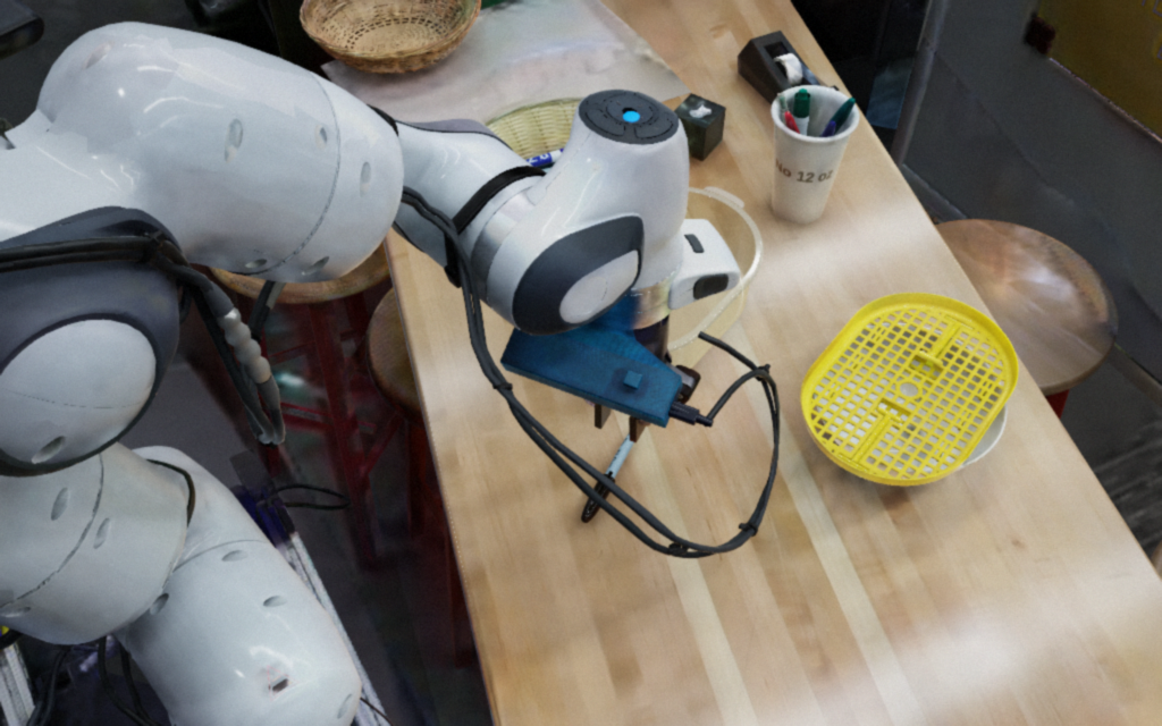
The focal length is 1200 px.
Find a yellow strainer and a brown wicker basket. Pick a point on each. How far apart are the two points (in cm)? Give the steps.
Yellow strainer: pixel (948, 309), depth: about 114.7 cm
Brown wicker basket: pixel (401, 60), depth: about 144.8 cm
Gap across the image: about 65.0 cm
Depth gap = 144.8 - 114.7 = 30.1 cm
Distance = sqrt(gap across the image^2 + depth gap^2) = sqrt(65.0^2 + 30.1^2) = 71.6 cm
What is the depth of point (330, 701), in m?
0.71
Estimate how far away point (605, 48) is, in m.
1.54
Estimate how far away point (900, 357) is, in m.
1.15
